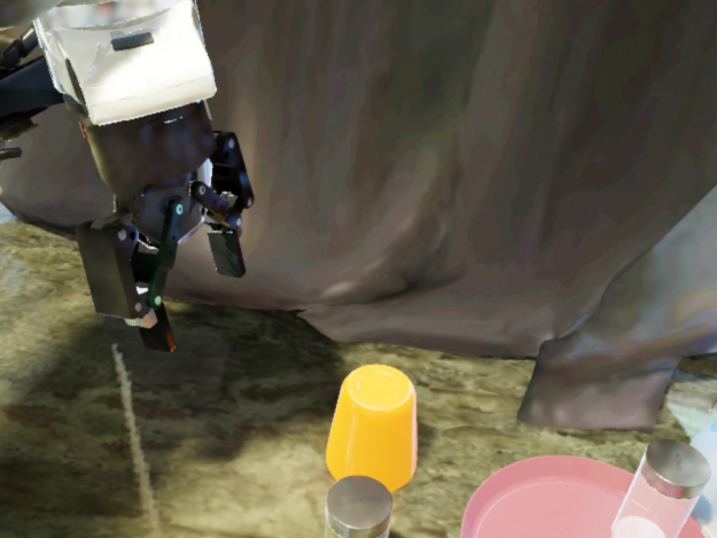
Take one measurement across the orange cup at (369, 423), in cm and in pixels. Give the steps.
Physical span ≈ 6.6 cm
Opposite edges: (334, 416), (416, 434)
Span in the image = √((416 − 334)² + (434 − 416)²) = 84 px
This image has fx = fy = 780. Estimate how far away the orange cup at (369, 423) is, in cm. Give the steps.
Depth = focal length × physical span ÷ span in the image = 780 × 6.6 ÷ 84 = 61.3 cm
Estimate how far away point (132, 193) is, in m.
0.456
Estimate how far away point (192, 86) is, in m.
0.379
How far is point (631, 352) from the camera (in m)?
0.685
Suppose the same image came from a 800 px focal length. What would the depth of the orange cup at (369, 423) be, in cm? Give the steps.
Depth = focal length × physical span ÷ span in the image = 800 × 6.6 ÷ 84 = 62.9 cm
